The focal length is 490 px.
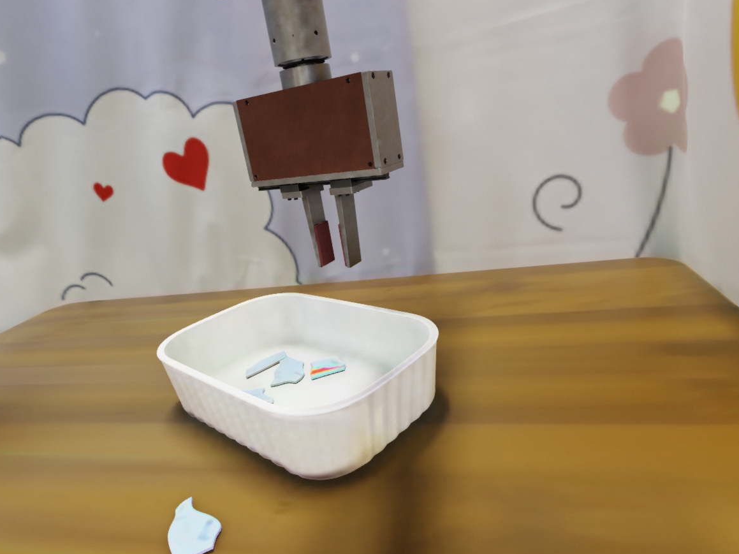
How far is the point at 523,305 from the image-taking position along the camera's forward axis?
0.58 meters

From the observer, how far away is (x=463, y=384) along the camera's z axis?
43.5 centimetres

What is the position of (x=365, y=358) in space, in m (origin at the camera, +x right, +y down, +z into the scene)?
(-0.005, 0.081, 0.486)

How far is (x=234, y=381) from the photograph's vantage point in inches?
19.45

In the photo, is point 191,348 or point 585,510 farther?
point 191,348

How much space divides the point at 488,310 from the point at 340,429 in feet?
1.01

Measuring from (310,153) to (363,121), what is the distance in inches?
2.48

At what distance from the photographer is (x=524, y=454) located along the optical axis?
1.111 feet

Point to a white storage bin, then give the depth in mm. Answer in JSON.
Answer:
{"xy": [203, 371], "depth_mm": 496}

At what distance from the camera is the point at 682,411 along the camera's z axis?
357 millimetres

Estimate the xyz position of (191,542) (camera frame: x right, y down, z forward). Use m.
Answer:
(-0.111, 0.165, 0.302)

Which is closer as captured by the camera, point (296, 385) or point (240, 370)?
point (296, 385)

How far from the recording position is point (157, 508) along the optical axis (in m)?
0.34

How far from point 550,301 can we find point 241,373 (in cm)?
35.6

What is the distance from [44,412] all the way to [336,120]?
16.63 inches

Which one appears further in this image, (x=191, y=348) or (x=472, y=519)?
(x=191, y=348)

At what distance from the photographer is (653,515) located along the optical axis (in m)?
0.28

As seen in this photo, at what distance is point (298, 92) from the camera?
0.43 metres
